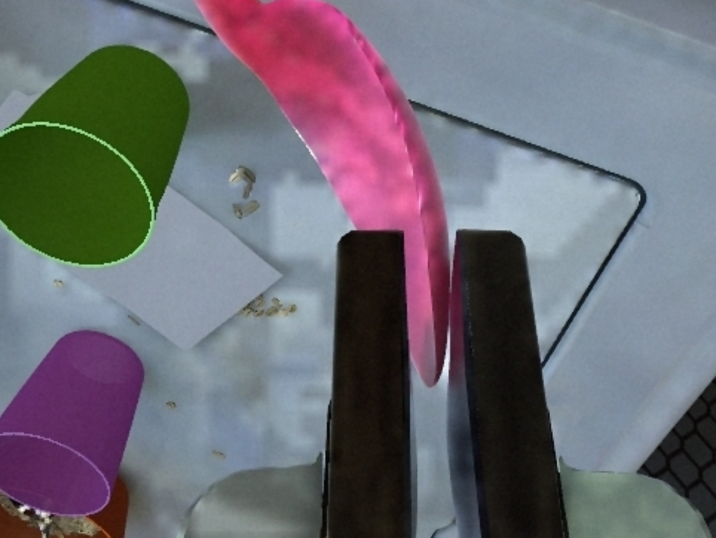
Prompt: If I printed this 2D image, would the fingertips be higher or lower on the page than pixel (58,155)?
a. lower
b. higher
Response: a.

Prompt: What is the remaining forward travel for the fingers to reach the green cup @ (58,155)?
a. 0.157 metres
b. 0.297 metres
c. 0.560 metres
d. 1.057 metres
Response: b.

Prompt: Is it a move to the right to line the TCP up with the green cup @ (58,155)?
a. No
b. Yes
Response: a.

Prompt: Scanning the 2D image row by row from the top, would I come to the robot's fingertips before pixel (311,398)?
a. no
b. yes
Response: b.

